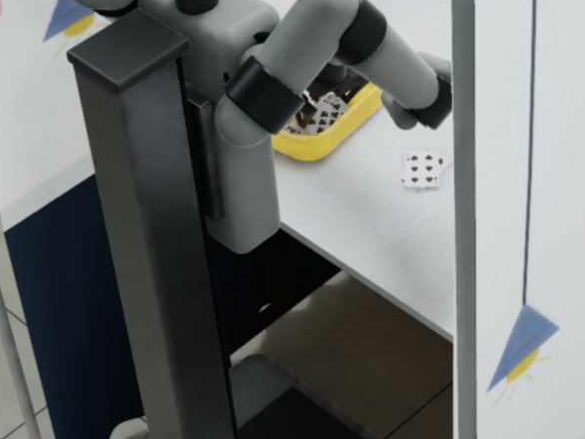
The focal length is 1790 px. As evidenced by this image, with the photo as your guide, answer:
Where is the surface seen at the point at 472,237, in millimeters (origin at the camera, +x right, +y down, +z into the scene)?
(186, 18, 1843)

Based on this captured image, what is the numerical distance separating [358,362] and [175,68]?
131.2cm

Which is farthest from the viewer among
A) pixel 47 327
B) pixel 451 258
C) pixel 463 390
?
pixel 47 327

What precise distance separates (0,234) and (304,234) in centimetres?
130.0

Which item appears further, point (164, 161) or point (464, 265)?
point (164, 161)

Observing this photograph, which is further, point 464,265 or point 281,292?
point 281,292

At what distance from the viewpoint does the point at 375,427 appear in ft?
11.255

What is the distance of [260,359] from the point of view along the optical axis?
331.8 centimetres

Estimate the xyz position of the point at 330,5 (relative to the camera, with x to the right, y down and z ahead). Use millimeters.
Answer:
(49, -276, 2301)

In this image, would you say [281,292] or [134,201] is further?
[281,292]

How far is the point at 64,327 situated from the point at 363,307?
74.9 centimetres

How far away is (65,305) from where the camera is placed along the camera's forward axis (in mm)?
3114

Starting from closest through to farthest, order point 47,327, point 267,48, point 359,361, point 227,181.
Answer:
point 267,48
point 227,181
point 47,327
point 359,361

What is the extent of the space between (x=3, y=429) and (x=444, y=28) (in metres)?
1.182

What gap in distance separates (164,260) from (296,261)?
1.067 meters

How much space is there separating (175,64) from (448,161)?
25.44 inches

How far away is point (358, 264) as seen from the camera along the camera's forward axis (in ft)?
8.908

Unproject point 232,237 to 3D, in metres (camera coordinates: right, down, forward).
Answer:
(-0.088, 0.026, 2.609)

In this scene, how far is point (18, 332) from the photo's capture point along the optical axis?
3679 millimetres

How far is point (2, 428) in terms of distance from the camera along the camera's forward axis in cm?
349.9

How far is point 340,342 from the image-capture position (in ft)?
11.790

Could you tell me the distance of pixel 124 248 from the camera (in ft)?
8.436

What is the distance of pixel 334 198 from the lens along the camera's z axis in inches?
111.10
